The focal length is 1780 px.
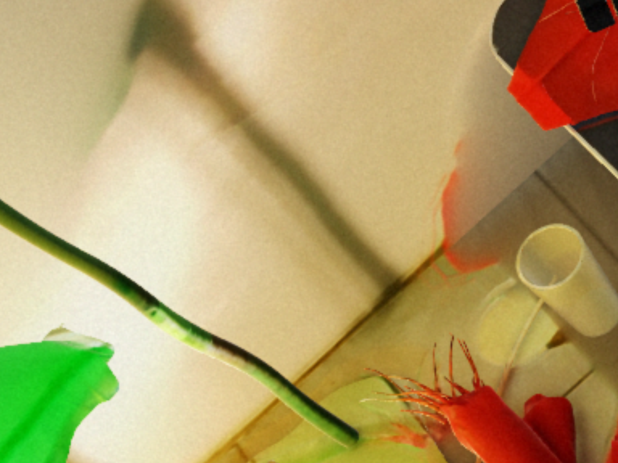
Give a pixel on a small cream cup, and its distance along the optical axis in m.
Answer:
[568, 286], 1.566 m

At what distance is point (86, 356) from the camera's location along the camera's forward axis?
4.800 feet

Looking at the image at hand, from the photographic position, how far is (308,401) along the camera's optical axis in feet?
5.421

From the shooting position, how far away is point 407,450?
1.695 m

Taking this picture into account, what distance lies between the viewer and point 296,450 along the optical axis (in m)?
1.760

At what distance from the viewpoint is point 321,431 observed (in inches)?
69.15

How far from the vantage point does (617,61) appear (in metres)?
1.457

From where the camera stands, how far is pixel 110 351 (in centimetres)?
146.8

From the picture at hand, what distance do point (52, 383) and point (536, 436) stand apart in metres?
0.421

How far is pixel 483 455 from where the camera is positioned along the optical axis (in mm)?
1567

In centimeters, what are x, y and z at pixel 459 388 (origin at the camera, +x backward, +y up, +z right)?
(-164.1, -14.4, 13.8)

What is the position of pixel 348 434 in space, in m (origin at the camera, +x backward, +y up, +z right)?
(-1.714, -0.193, 0.038)
